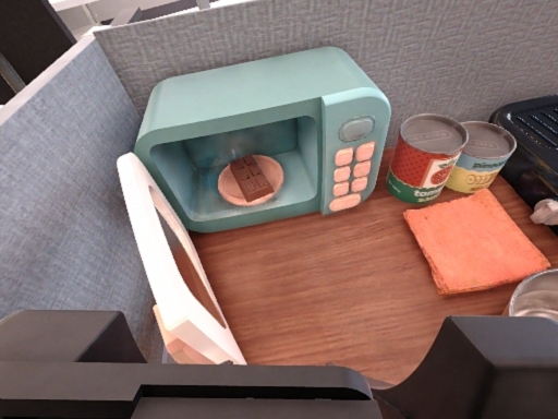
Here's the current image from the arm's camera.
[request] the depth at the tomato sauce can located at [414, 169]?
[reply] The tomato sauce can located at [414, 169] sits about 29.6 cm away.
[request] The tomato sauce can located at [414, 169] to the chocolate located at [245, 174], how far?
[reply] Around 18.6 cm.
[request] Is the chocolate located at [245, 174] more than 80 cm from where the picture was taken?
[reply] No.
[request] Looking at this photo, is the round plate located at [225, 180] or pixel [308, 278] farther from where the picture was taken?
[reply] The round plate located at [225, 180] is further.
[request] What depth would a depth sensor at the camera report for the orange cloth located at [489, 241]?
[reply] Depth: 28.3 cm.
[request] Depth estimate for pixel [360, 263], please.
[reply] Looks like 29.7 cm.
